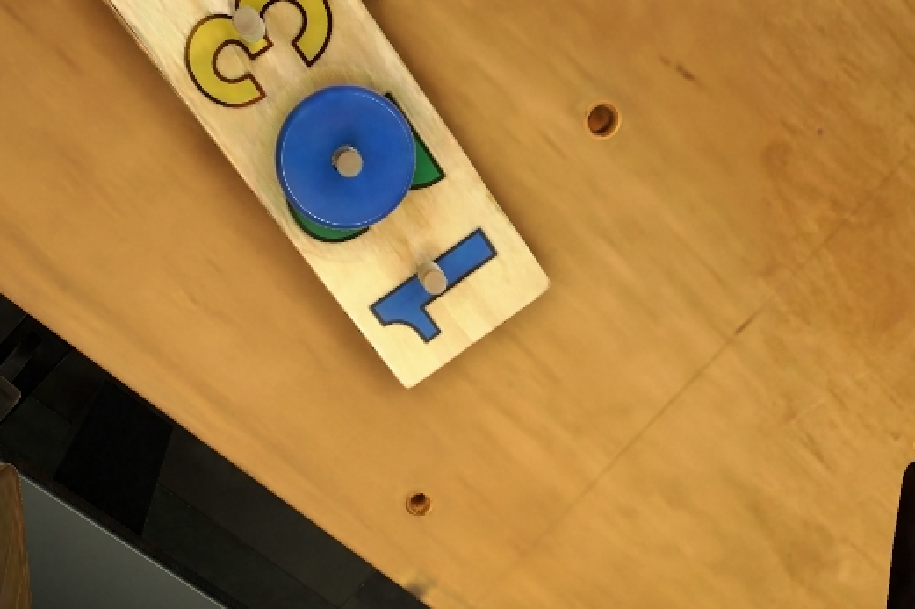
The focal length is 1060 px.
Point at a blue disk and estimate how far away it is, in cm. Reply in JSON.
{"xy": [355, 207], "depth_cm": 28.7}
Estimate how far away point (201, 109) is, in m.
0.29
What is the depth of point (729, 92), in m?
0.31
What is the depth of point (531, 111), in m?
0.30
